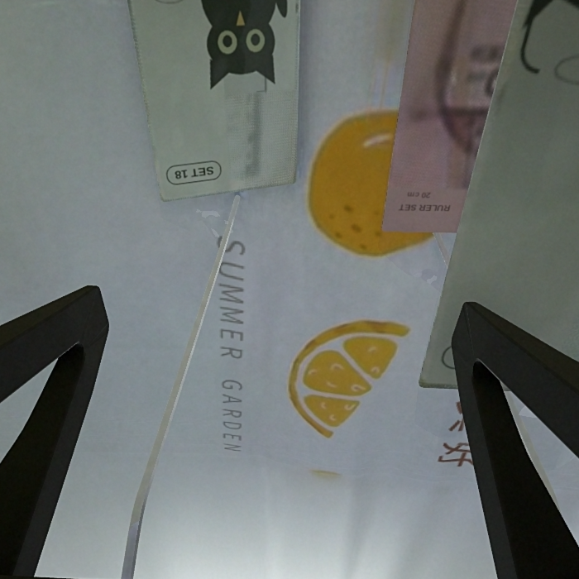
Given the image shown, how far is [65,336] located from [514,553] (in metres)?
0.099

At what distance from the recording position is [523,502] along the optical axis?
0.095 m

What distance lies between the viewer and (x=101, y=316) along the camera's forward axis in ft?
0.383

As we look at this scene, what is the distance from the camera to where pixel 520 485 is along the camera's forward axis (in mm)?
96

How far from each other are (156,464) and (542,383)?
0.127 meters

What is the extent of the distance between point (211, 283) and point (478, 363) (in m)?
0.156

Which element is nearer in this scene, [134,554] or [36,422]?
[36,422]

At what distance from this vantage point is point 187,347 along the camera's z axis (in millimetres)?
203

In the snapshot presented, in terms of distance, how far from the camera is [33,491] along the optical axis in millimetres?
93

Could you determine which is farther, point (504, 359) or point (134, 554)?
point (134, 554)

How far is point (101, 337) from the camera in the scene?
11.7 cm

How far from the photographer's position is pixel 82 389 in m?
0.108

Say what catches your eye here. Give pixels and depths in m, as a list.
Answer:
- white wire rack [155, 461]: 0.161 m

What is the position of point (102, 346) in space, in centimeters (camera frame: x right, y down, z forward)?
(-4.7, 1.5, 11.9)

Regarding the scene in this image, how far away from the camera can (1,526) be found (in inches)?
3.54

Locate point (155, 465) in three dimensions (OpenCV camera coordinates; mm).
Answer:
(-45, 60, 160)

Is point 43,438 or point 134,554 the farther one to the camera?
point 134,554

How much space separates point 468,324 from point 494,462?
31 millimetres
